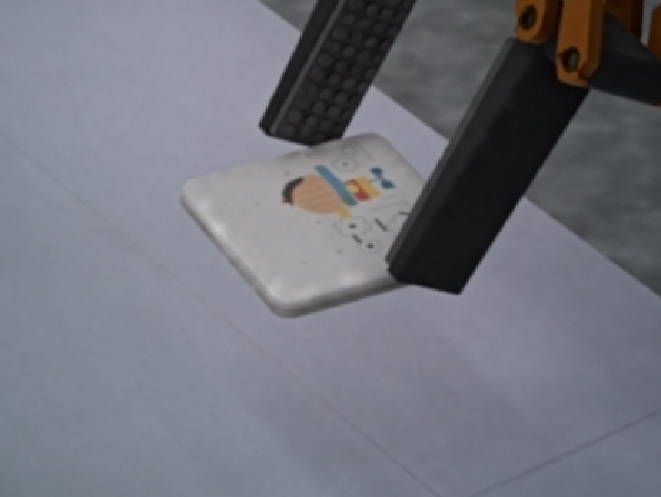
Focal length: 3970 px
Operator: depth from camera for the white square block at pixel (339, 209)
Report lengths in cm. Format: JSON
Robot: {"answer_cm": 96.3}
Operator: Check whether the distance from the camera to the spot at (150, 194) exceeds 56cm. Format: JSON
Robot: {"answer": true}
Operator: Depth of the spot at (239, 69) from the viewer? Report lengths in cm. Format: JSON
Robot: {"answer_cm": 114.5}
